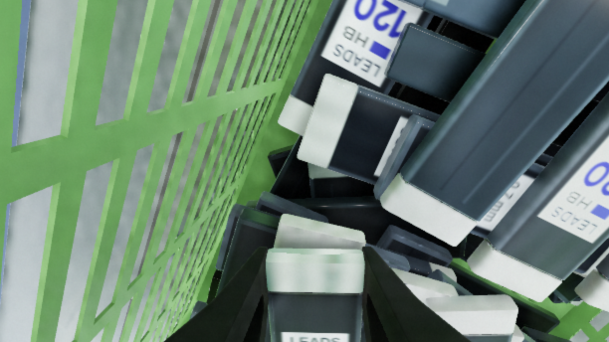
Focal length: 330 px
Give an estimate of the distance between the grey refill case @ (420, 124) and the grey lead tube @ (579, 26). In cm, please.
4.7 centimetres
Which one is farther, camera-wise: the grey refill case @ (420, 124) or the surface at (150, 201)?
The grey refill case @ (420, 124)
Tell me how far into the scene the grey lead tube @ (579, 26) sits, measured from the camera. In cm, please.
8.4 centimetres
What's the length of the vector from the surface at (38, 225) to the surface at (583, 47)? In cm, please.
27.3 centimetres
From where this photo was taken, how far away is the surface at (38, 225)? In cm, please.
20.6 centimetres
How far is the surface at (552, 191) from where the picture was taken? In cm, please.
10.2 centimetres
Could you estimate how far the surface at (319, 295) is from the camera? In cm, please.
10.6 centimetres
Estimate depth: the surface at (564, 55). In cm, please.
8.7 centimetres
